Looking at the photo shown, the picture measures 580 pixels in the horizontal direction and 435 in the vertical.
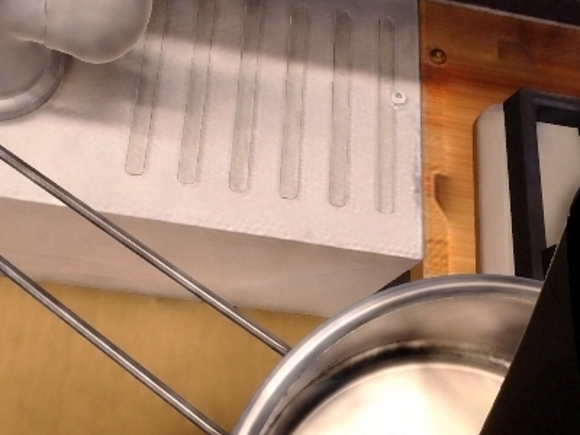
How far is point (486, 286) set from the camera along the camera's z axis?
0.123m

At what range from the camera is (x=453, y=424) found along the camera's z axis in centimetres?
14.2

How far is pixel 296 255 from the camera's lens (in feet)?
0.858

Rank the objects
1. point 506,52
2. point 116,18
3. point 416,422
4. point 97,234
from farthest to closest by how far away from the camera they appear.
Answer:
point 506,52
point 97,234
point 116,18
point 416,422

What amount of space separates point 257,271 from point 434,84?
102mm

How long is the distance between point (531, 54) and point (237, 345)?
0.178 metres

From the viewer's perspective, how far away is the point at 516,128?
0.265 meters

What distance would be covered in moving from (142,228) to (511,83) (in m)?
0.161

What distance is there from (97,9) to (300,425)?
128mm

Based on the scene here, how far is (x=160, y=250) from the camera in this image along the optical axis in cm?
26.5

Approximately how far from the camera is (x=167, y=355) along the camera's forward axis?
31.3cm

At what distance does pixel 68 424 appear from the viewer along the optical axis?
29.2 cm

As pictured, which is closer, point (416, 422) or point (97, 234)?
point (416, 422)

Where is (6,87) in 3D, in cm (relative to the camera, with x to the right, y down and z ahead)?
(-9.3, -4.2, 22.5)

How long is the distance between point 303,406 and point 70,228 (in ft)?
0.466

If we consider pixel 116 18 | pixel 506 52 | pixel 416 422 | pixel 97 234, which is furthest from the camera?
pixel 506 52

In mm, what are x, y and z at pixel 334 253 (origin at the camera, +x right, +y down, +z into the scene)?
(16, 13, 256)

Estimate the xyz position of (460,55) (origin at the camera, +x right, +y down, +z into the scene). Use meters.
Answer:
(0.068, -0.065, 0.295)

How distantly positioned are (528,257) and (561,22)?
0.402ft

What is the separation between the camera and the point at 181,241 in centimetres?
25.4

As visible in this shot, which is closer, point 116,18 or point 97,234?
point 116,18

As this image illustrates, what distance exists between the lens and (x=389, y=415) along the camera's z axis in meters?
0.140
